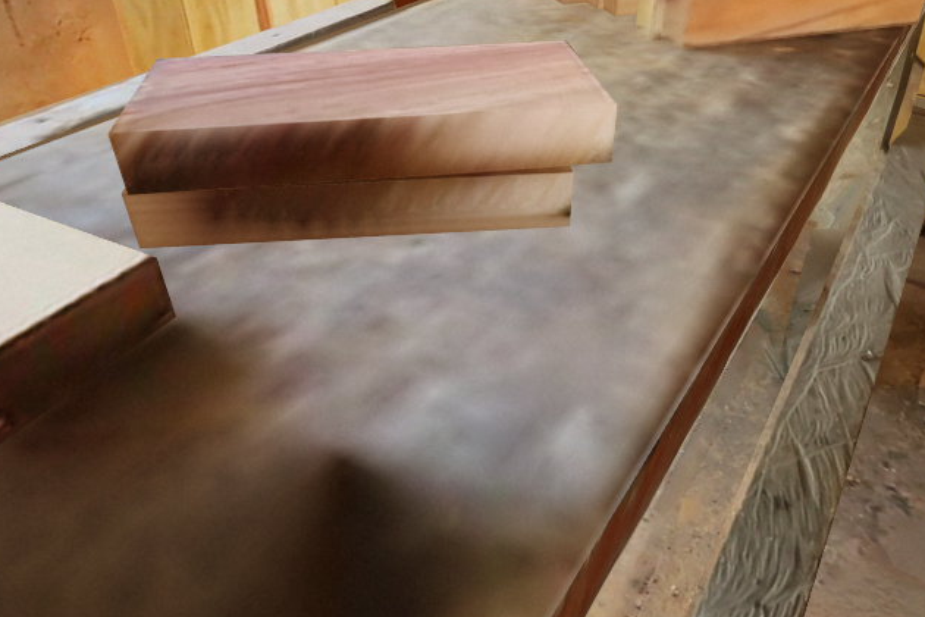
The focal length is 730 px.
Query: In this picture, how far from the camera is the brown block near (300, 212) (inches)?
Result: about 10.4 inches
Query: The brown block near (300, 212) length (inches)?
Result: about 6.2 inches
